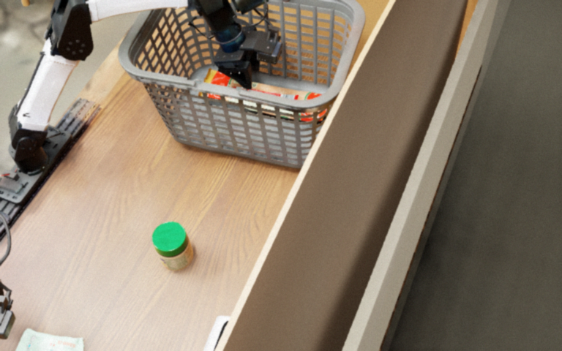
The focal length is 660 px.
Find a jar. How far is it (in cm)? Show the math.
Location: (187, 253)
Edge pixels: (161, 262), (192, 249)
Size in the image = sqrt((192 - 161)**2 + (262 - 249)**2) = 34 px
Physical size ~ 6.4 cm
Distance from the camera = focal length * physical size / size in the image = 660 * 6.4 / 34 = 124.2 cm
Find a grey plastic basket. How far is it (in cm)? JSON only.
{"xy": [199, 116], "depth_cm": 132.3}
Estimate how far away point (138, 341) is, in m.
1.230
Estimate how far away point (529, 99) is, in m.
2.443
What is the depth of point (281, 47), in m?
1.323
